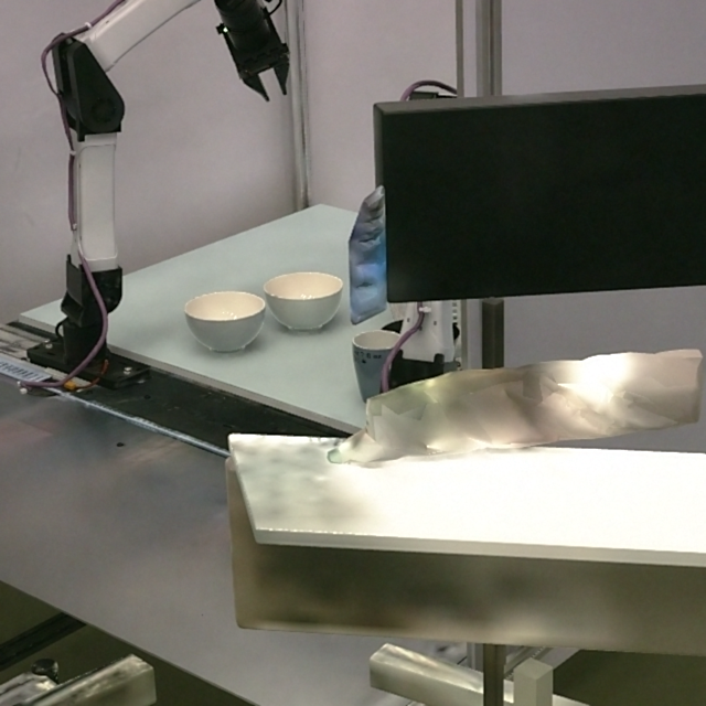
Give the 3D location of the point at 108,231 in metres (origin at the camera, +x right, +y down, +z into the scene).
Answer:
(-0.341, -0.170, 2.522)

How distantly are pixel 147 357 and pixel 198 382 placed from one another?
10.0 centimetres

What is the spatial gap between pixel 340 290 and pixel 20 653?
87.7 cm

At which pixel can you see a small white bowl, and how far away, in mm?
(310,298), 2662 mm

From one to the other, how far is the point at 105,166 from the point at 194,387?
33.9 centimetres

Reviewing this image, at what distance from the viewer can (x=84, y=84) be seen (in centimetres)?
241.8

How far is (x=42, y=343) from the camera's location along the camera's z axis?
2.651 meters

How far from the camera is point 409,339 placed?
7.118ft

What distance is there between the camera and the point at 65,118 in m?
2.461

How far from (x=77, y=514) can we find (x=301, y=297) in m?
0.694

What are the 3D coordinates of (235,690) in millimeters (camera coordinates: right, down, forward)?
(-119, 340, 1825)

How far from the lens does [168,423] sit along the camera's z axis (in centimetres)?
242.0

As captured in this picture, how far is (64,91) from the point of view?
247.2 cm

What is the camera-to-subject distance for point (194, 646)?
190.3cm

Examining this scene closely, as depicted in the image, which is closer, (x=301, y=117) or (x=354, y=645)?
(x=354, y=645)

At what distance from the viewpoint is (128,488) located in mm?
2251

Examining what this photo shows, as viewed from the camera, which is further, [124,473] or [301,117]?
[301,117]

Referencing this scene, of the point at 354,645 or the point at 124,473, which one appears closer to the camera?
the point at 354,645
